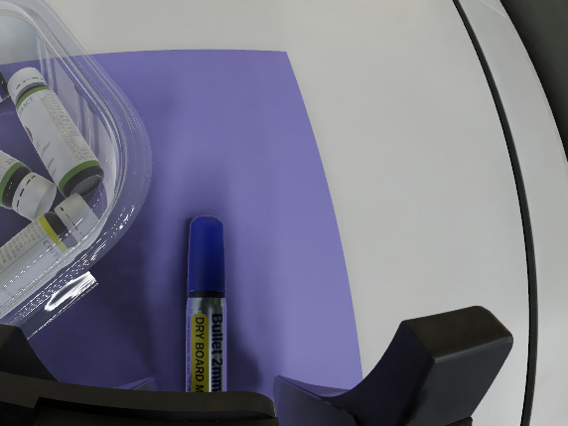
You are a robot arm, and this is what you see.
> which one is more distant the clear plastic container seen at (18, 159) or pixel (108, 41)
Pixel (108, 41).
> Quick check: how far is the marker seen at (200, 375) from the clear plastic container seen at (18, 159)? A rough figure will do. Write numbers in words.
Eleven centimetres.
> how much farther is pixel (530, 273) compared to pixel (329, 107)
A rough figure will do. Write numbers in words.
Six centimetres.
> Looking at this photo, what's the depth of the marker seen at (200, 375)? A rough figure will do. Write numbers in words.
Fourteen centimetres.
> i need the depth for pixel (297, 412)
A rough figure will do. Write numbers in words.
Eleven centimetres.
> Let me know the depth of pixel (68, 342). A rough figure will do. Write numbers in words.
Fourteen centimetres.
